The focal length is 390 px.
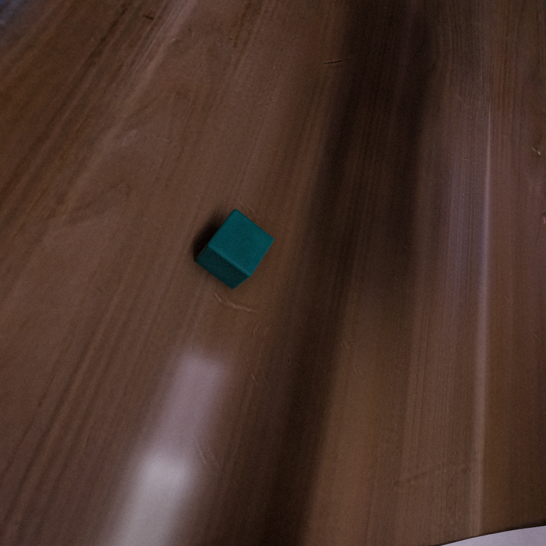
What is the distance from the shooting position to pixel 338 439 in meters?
0.212

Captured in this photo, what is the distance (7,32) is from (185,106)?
0.308ft

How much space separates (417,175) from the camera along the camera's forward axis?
1.012 ft

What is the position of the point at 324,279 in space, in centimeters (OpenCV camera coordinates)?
(3.2, 0.4, 23.9)

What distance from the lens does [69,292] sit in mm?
177

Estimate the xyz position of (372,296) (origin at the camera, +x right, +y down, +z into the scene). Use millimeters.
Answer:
(64, 16, 251)

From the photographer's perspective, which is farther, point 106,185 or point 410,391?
point 410,391

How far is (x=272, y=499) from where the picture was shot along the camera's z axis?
0.188 m

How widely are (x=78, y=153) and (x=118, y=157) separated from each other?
0.019 m

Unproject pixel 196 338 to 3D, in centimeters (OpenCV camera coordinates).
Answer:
(-3.8, 3.3, 19.5)

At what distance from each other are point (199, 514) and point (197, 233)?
13.4 cm

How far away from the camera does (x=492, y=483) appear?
247 mm

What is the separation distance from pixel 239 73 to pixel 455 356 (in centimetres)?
24.2

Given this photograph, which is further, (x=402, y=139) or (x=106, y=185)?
(x=402, y=139)

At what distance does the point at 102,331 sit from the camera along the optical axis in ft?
0.584

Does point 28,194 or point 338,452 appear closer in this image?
point 28,194

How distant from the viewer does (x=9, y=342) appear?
0.531 ft

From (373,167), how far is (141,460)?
239 mm

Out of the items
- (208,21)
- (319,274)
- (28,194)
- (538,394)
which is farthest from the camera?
(538,394)

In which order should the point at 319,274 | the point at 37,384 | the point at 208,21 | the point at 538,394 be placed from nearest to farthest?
1. the point at 37,384
2. the point at 319,274
3. the point at 208,21
4. the point at 538,394

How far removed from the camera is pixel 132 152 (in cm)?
21.1

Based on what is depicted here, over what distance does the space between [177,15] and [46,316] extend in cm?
20.7

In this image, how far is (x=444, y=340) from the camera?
10.52 inches
